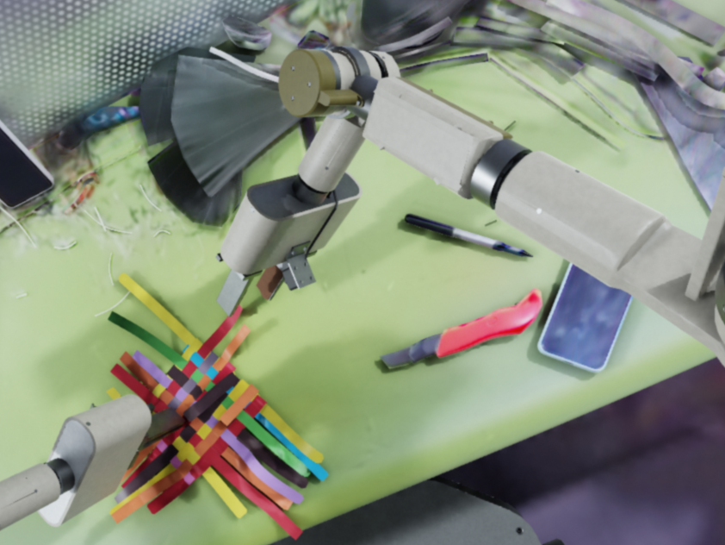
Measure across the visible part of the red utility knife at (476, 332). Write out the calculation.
True size: about 17.2 cm
Endpoints: (401, 366), (542, 304)
Apparent size = sqrt((542 - 401)^2 + (366 - 304)^2) = 154 px
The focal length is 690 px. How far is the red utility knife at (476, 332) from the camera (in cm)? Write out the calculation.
Distance from the camera = focal length * true size / apparent size = 690 * 17.2 / 154 = 77.1 cm
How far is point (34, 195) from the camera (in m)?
0.957
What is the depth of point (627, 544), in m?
1.432
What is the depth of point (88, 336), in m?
0.917
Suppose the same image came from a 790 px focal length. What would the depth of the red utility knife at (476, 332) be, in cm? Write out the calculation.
Distance from the camera = focal length * true size / apparent size = 790 * 17.2 / 154 = 88.2 cm
